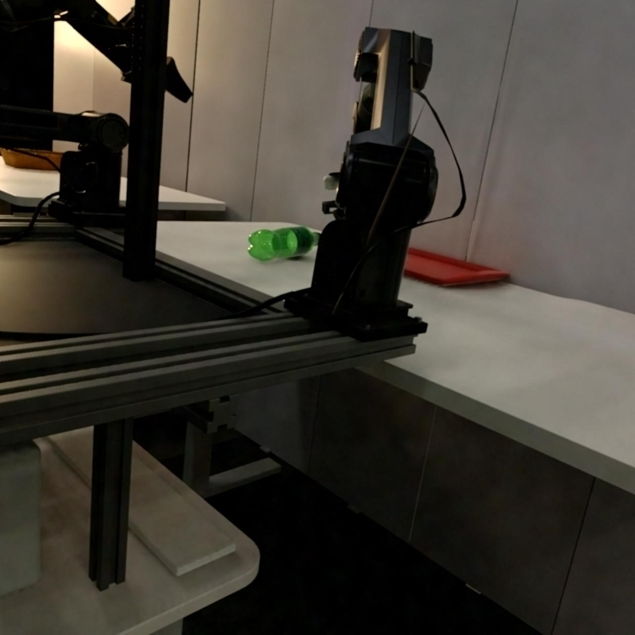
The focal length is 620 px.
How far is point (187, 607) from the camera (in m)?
0.693
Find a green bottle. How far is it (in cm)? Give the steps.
Position in the image: (286, 246)
Edges: (282, 227), (285, 257)
Size in the image = √((285 − 282)² + (257 − 227)²) = 30 px
Physical size ≈ 6.1 cm
Distance from the camera = focal length × physical size ÷ size in the image = 620 × 6.1 ÷ 30 = 126.1 cm
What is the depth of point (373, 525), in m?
1.718
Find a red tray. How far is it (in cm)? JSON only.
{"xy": [438, 274], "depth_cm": 132.2}
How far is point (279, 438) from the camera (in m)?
1.992
